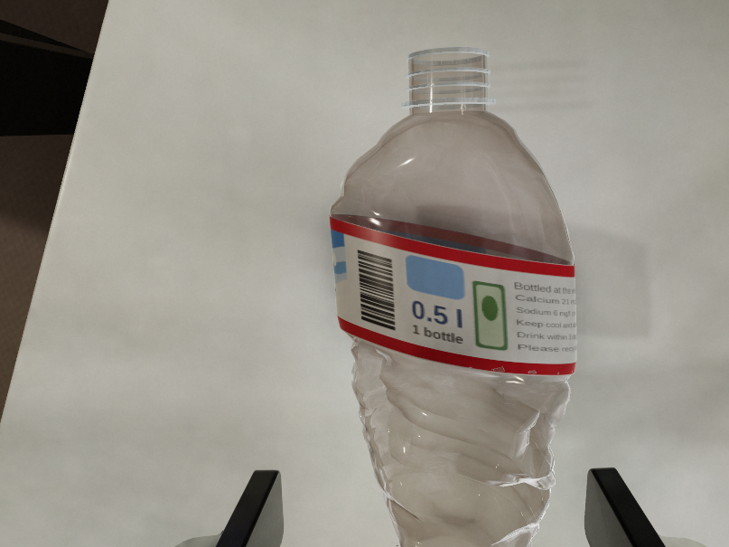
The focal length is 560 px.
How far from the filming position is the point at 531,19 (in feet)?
0.629

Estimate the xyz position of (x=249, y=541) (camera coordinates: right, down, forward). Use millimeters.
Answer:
(-26, 61, 131)

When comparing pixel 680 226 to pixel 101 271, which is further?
pixel 101 271

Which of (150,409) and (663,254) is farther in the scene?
(150,409)

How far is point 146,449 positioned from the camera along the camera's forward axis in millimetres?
248

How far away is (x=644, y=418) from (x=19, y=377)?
0.260 metres

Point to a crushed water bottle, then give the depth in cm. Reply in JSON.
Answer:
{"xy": [462, 384], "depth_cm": 17.8}

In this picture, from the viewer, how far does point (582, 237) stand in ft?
0.683

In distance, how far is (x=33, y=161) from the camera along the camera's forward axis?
3.287ft

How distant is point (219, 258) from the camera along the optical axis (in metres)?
0.225

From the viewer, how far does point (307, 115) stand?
0.682 feet

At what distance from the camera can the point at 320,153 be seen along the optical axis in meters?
0.211

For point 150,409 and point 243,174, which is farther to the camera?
point 150,409

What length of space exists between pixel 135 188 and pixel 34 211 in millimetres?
941

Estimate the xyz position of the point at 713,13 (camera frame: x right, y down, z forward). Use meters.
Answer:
(0.124, -0.093, 0.185)

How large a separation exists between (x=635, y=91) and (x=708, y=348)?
4.18 inches

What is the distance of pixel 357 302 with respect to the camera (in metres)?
0.178

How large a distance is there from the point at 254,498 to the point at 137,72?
0.514 feet
